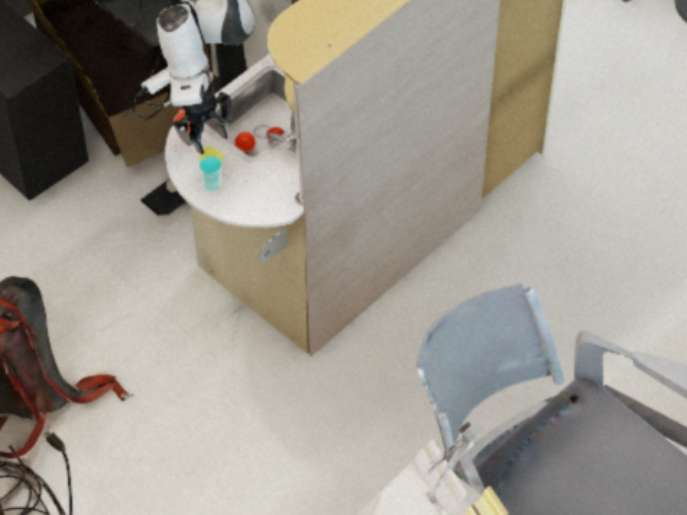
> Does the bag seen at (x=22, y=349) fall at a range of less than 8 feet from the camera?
Nope.
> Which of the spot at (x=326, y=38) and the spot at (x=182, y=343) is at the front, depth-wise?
The spot at (x=326, y=38).
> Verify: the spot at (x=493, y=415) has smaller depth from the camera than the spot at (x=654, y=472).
Nope.
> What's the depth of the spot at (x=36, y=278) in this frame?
Around 15.2 feet.
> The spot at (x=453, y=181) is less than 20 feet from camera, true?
Yep.
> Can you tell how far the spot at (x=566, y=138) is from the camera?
Around 16.1 feet.
